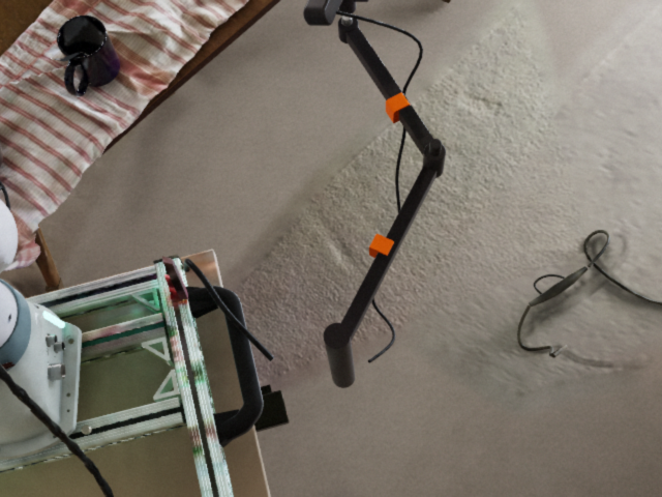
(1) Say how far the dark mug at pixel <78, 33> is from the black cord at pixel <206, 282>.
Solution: About 0.54 meters.
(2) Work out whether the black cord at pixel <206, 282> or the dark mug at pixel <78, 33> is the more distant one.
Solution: The dark mug.
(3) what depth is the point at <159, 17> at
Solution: About 1.58 meters.
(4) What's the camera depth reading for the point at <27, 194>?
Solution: About 1.49 meters.
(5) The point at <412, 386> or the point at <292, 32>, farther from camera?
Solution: The point at <292, 32>.
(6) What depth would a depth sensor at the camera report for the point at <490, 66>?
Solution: About 2.47 meters.
